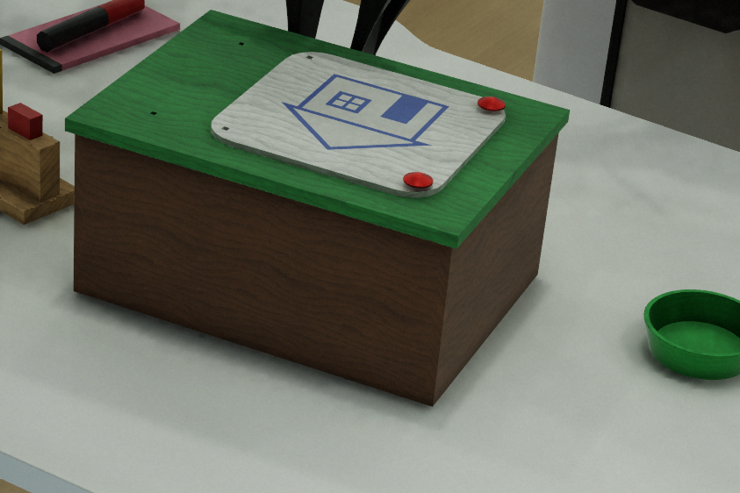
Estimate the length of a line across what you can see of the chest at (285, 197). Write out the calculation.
Actual span ≈ 28.0 cm
Edge pixels: (74, 139), (538, 268)
Apparent span = √((538 - 74)² + (268 - 139)²) = 482 px
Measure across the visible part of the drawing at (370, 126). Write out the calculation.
Actual span ≈ 13.7 cm
Edge pixels: (245, 91), (474, 156)
Apparent span = √((474 - 245)² + (156 - 91)²) = 238 px
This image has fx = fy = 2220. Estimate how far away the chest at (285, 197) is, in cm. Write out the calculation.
Depth = focal length · actual span / apparent span = 2220 · 28.0 / 482 = 129.0 cm
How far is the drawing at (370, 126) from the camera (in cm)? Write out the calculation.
Depth = focal length · actual span / apparent span = 2220 · 13.7 / 238 = 127.8 cm
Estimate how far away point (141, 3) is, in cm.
156.3
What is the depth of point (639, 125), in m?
1.519
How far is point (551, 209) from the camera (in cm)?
140.9
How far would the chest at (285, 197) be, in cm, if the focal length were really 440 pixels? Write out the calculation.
Depth = focal length · actual span / apparent span = 440 · 28.0 / 482 = 25.6 cm
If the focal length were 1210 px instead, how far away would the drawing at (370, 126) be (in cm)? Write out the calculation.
Depth = focal length · actual span / apparent span = 1210 · 13.7 / 238 = 69.7 cm
